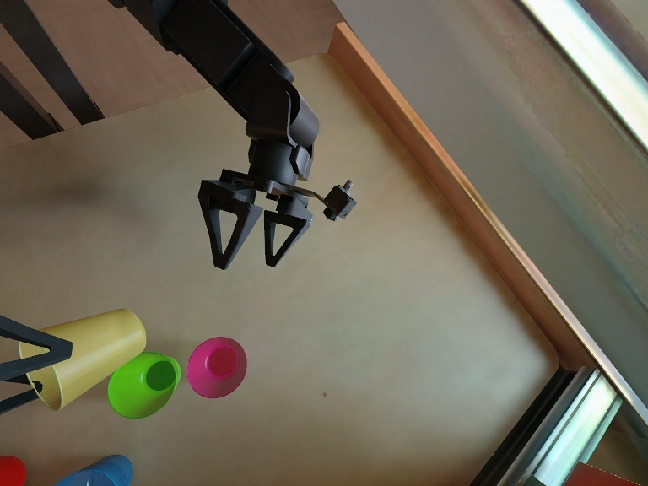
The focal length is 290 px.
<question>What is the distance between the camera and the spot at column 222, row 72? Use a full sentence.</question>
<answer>The estimated depth of the spot at column 222, row 72 from the camera is 332 millimeters.</answer>
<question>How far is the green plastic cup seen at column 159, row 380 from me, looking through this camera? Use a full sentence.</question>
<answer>From the viewpoint of this photo, the green plastic cup seen at column 159, row 380 is 438 millimeters away.</answer>
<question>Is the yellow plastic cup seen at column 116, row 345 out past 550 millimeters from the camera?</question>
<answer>No.</answer>
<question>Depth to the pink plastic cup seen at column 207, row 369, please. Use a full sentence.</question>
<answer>In camera coordinates, the pink plastic cup seen at column 207, row 369 has a depth of 457 millimeters.</answer>
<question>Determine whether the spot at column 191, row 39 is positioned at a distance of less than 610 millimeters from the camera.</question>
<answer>Yes.</answer>
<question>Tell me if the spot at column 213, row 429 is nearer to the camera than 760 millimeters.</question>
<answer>Yes.</answer>
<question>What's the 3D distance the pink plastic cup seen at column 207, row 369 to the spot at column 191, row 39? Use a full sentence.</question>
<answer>In the real scene, the pink plastic cup seen at column 207, row 369 and the spot at column 191, row 39 are separated by 457 millimeters, point to point.</answer>
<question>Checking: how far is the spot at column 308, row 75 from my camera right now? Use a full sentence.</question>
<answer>Measured from the camera, the spot at column 308, row 75 is 692 millimeters away.</answer>
